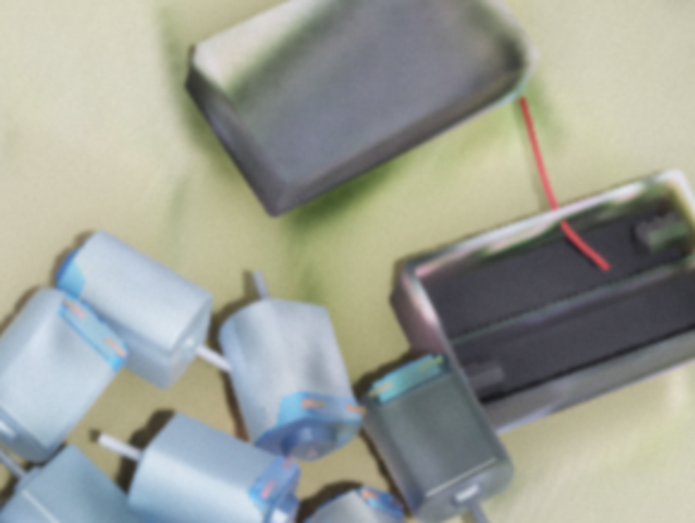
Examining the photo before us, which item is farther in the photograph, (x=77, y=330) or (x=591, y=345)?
(x=591, y=345)

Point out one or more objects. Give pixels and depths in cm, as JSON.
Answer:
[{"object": "battery holder", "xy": [328, 118], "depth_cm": 64.5}]

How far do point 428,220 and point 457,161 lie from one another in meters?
0.014

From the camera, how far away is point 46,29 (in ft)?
2.164

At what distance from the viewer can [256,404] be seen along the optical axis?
1.984 feet

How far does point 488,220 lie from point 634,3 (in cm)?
5.8

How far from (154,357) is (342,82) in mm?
71

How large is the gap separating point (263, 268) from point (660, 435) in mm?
79

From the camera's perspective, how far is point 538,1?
682 mm

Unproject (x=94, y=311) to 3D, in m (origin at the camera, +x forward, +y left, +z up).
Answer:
(0.609, 0.044, -0.009)

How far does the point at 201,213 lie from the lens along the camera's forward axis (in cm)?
64.9

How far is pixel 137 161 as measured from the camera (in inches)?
25.64

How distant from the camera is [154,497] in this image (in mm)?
590

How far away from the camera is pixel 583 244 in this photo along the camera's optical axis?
2.125 ft

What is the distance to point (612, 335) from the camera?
0.651 m

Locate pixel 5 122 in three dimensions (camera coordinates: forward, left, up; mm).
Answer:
(650, 63, 26)

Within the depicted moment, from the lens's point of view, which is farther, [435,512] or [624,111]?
[624,111]
